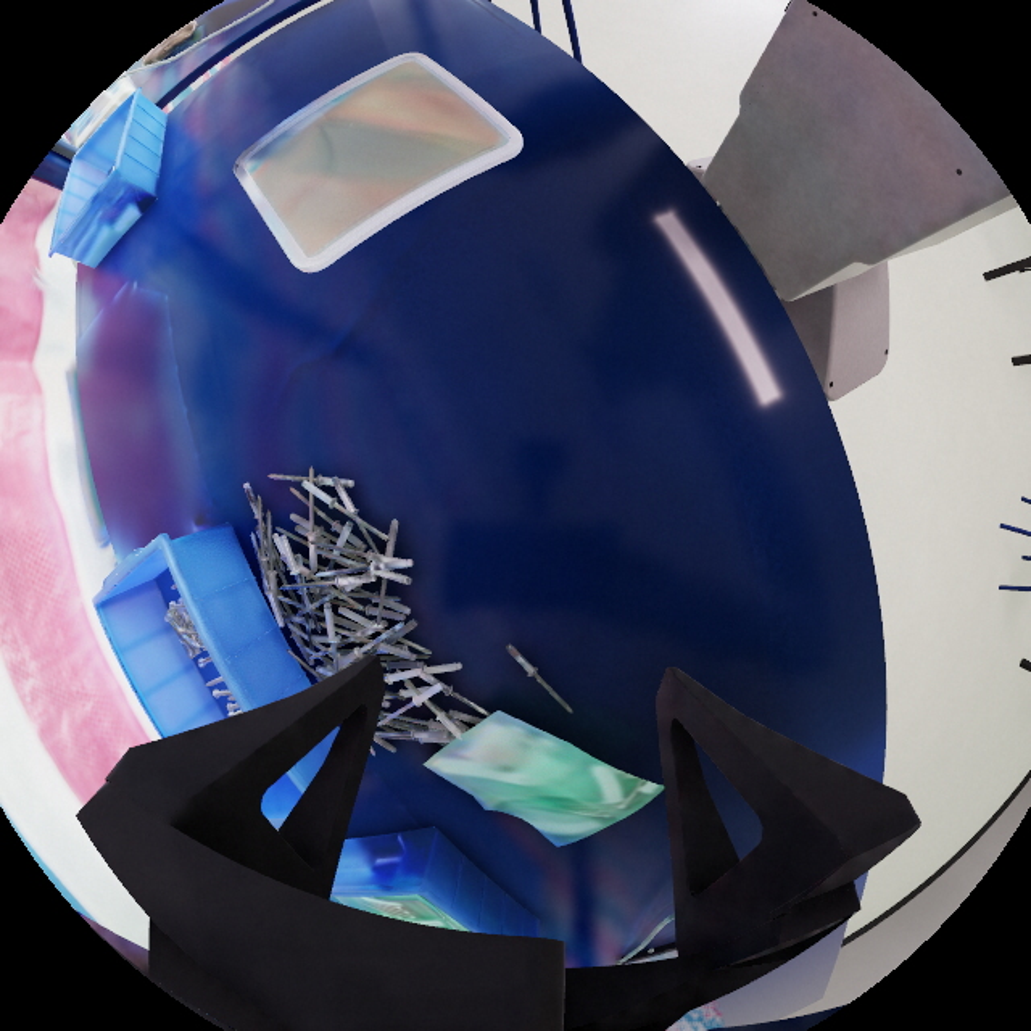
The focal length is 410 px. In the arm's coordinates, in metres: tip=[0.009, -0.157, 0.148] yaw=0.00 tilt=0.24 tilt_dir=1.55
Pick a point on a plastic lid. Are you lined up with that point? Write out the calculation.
Plastic lid: at (401, 102)
Where the gripper would land: (525, 608)
Error right in the picture ≈ -0.083 m
Error up in the picture ≈ 0.265 m
Picture right, in the arm's axes = (cos(yaw), sin(yaw)) = (cos(0.00), sin(0.00)) = (1.000, 0.000)
Picture up, in the arm's axes = (-sin(yaw), cos(yaw)) = (0.000, 1.000)
Move = error right × picture right + error up × picture up = -0.083 × (1.000, 0.000) + 0.265 × (0.000, 1.000) = (-0.083, 0.265) m
New position = tip + move = (0.009, -0.157) + (-0.083, 0.265) = (-0.074, 0.108) m
Length of the move = √((-0.083)² + 0.265²) = 0.278 m
Lined up (within 0.02 m)? 0.278 ≥ 0.02, so no
